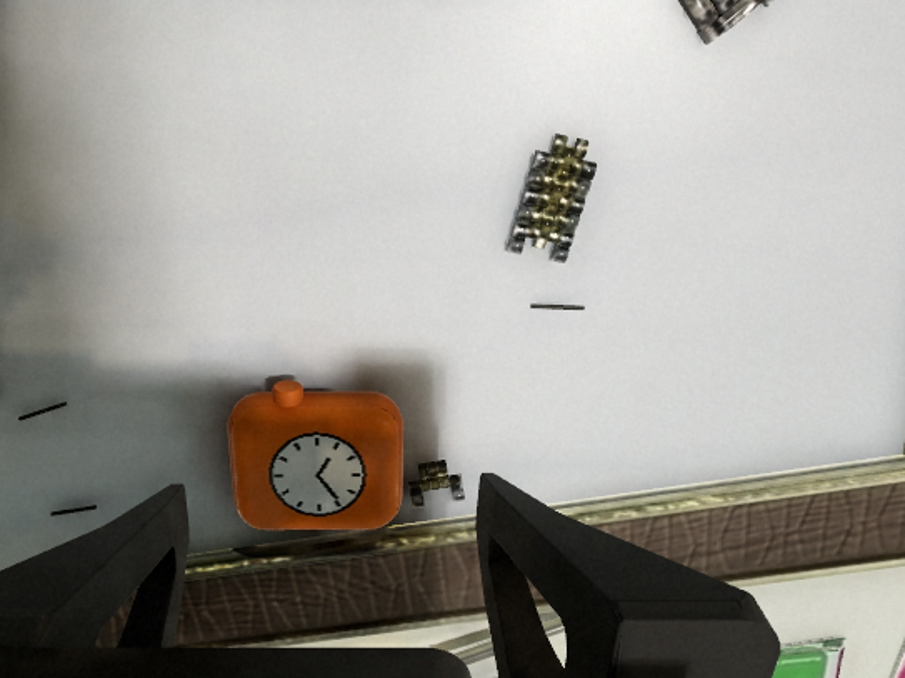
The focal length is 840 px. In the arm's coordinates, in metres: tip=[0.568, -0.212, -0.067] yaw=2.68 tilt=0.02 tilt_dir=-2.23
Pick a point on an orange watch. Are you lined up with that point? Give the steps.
Orange watch: at (332, 447)
Going straight down, the gripper lands at: (332, 464)
Error right in the picture ≈ 0.000 m
Error up in the picture ≈ 0.004 m
Picture right, in the arm's axes = (cos(yaw), sin(yaw)) = (cos(2.68), sin(2.68)) = (-0.895, 0.445)
Picture up, in the arm's axes = (-sin(yaw), cos(yaw)) = (-0.445, -0.895)
Move = error right × picture right + error up × picture up = 0.000 × (-0.895, 0.445) + 0.004 × (-0.445, -0.895) = (-0.002, -0.004) m
Goal = tip + move = (0.568, -0.212) + (-0.002, -0.004) = (0.566, -0.216) m
Length of the move = √((-0.002)² + (-0.004)²) = 0.004 m
Lined up (within 0.02 m)? 0.004 < 0.02, so yes
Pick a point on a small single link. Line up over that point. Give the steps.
Small single link: at (440, 475)
Going straight down, the gripper lands at: (332, 464)
Error right in the picture ≈ 0.026 m
Error up in the picture ≈ -0.009 m
Picture right, in the arm's axes = (cos(yaw), sin(yaw)) = (cos(2.68), sin(2.68)) = (-0.895, 0.445)
Picture up, in the arm's axes = (-sin(yaw), cos(yaw)) = (-0.445, -0.895)
Move = error right × picture right + error up × picture up = 0.026 × (-0.895, 0.445) + (-0.009) × (-0.445, -0.895) = (-0.019, 0.020) m
Goal = tip + move = (0.568, -0.212) + (-0.019, 0.020) = (0.549, -0.192) m
Length of the move = √((-0.019)² + 0.020²) = 0.028 m
Lined up before the move (within 0.02 m)? 0.028 ≥ 0.02, so no
